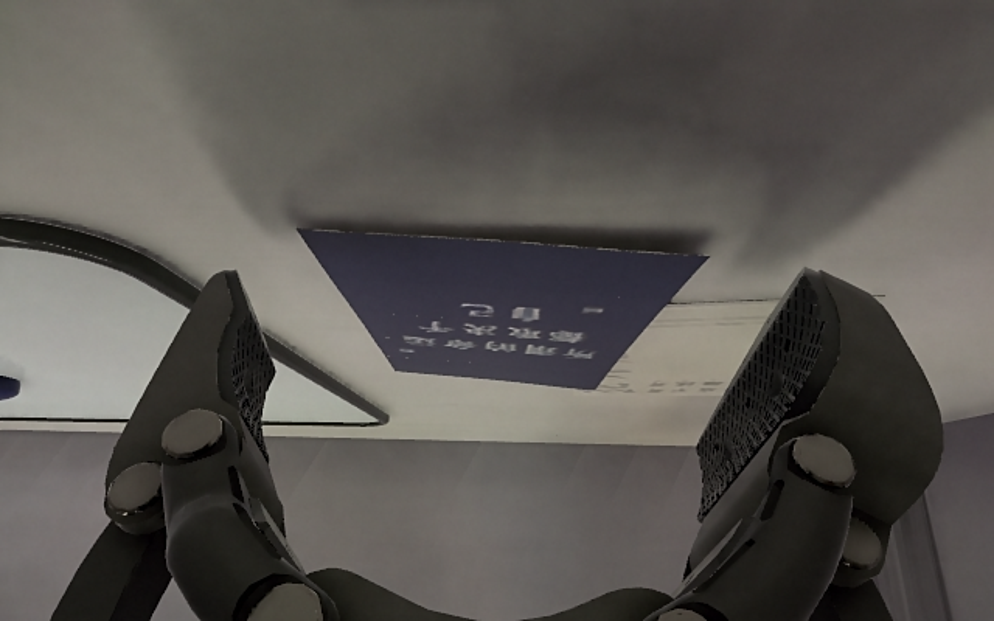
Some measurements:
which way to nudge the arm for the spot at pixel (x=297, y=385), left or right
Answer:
Left
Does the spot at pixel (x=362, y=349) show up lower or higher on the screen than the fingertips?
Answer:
Lower
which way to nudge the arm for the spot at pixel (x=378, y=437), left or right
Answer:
Left
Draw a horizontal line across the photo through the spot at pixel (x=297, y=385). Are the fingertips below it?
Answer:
No
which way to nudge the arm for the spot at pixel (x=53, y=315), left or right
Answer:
Left
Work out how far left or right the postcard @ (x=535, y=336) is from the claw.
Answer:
Right by 0.9 cm
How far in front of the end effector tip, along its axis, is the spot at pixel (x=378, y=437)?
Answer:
14.9 cm
